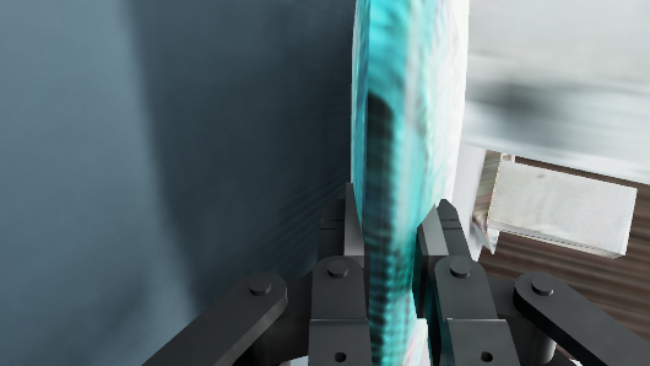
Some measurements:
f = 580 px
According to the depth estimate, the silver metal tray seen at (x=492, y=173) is seventy-five centimetres from the camera.
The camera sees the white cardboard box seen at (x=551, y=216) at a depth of seventy-three centimetres.
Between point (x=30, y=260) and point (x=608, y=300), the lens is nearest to point (x=30, y=260).
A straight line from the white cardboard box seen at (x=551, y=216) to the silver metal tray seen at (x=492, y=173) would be nine centimetres long.
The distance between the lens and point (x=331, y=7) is twenty-one centimetres.
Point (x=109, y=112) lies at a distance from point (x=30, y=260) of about three centimetres.
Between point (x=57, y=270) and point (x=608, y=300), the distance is one hundred thirty-nine centimetres.
